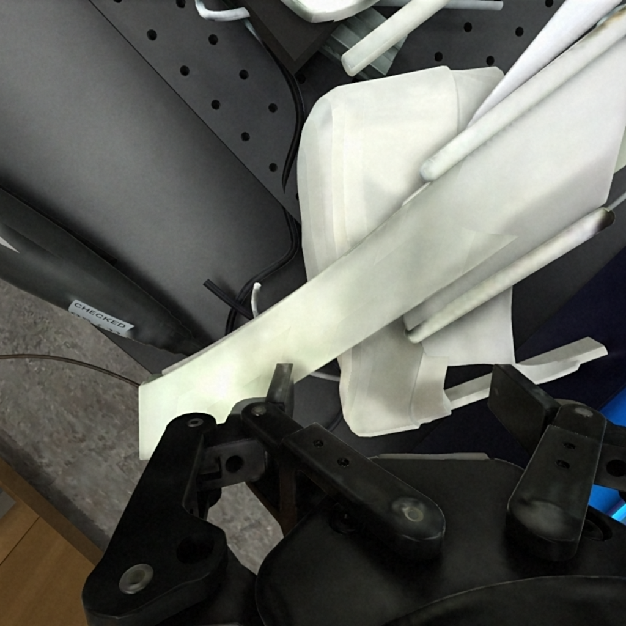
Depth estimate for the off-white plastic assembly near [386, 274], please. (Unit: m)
Maybe 0.157m.
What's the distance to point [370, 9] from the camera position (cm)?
About 20.1cm.
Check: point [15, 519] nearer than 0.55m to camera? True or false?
False
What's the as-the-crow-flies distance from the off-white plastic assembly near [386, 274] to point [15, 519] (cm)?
Approximately 122.9cm.
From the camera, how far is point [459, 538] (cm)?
I'd estimate 7.1cm.
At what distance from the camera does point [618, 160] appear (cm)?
Its depth is about 16.1cm.
